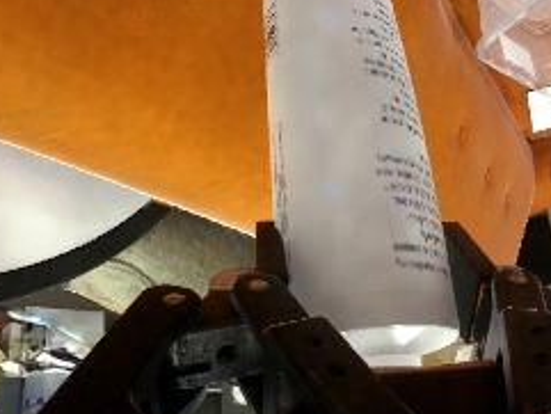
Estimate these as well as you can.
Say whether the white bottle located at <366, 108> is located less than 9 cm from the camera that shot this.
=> No.
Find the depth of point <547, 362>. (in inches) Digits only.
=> 3
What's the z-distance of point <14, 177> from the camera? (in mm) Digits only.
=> 481
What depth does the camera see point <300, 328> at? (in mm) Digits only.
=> 97
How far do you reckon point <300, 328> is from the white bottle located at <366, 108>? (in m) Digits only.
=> 0.08
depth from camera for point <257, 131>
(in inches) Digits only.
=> 22
